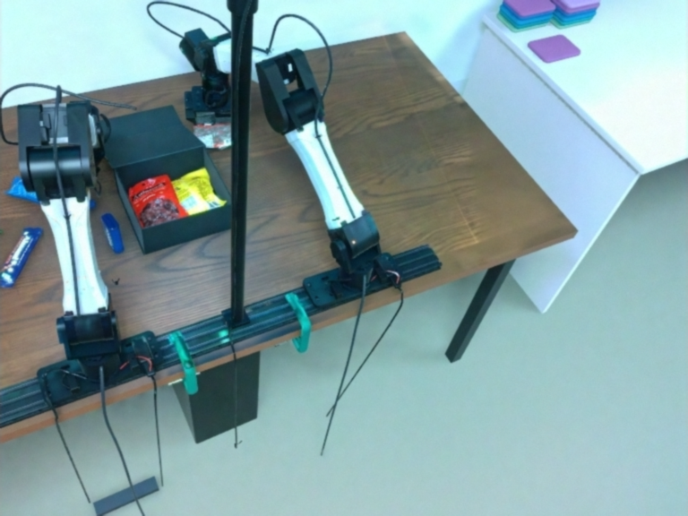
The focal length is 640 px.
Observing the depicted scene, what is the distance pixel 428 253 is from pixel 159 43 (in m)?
0.887

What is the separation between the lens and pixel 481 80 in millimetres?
2166

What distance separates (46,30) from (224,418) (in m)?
1.076

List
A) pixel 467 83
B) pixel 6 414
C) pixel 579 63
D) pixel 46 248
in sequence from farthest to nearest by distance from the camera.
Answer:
pixel 467 83 → pixel 579 63 → pixel 46 248 → pixel 6 414

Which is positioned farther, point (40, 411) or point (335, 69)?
point (335, 69)

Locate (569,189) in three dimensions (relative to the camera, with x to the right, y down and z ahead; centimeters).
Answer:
(68.7, -20.9, 196.1)

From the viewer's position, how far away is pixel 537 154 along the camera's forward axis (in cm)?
203.9

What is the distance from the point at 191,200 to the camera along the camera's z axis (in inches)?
52.96

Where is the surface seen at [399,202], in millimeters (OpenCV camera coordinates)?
(129, -127, 1482)

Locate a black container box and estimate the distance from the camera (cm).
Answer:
(133, 143), 145.0 cm

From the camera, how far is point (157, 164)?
1378mm

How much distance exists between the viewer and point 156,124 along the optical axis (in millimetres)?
1534

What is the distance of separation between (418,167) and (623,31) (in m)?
1.011

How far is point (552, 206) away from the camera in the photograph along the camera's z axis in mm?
1538

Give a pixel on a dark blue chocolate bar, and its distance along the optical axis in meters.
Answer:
(15, 264), 1.235 meters

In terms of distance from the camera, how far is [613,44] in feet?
6.606

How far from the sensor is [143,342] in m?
1.129

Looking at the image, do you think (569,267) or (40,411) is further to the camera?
(569,267)

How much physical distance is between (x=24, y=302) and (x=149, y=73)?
758 mm
